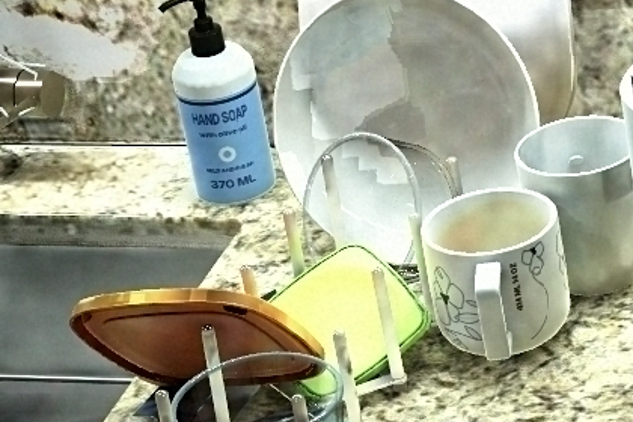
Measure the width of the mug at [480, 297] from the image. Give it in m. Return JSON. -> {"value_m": 0.1}
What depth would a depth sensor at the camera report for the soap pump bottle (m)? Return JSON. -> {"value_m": 2.9}
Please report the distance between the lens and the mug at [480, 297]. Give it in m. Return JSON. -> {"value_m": 2.5}
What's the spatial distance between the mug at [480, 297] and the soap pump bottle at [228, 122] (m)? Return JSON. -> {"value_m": 0.4}
